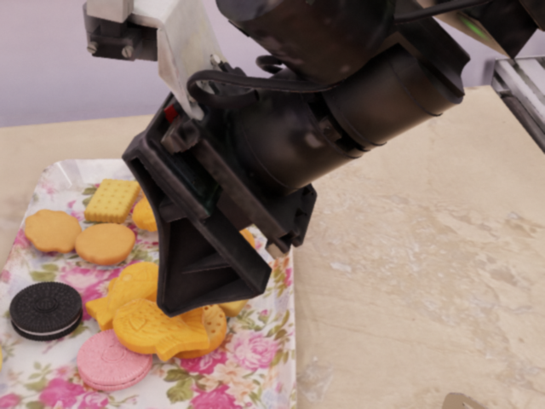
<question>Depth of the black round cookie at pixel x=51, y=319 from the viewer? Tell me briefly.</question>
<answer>Somewhere near 551 millimetres.</answer>
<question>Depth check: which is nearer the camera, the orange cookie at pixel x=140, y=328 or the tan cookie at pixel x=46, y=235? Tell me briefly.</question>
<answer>Should be the orange cookie.</answer>
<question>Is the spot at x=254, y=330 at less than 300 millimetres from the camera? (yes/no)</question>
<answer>no</answer>
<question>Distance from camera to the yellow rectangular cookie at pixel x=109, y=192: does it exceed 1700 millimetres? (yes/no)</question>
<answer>no</answer>
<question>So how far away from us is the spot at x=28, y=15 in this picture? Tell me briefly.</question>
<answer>About 788 millimetres from the camera.</answer>
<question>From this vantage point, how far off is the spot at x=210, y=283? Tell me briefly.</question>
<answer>Its depth is about 471 millimetres.</answer>
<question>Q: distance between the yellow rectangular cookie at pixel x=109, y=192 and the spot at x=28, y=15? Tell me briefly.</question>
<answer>Roughly 219 millimetres in a straight line.</answer>
